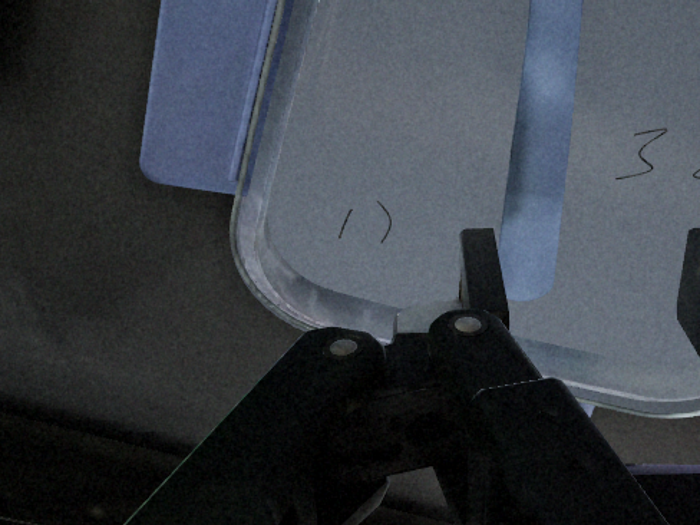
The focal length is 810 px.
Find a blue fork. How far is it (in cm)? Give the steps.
Pixel: (534, 118)
Endpoints: (510, 146), (569, 153)
Span in pixels = √((569 - 510)² + (153 - 146)²) = 59 px
Actual span ≈ 1.5 cm
Distance = focal length · actual span / span in pixels = 810 · 1.5 / 59 = 20.6 cm
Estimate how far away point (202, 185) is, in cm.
20.0
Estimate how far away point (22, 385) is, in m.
0.276
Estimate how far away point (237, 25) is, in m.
0.173
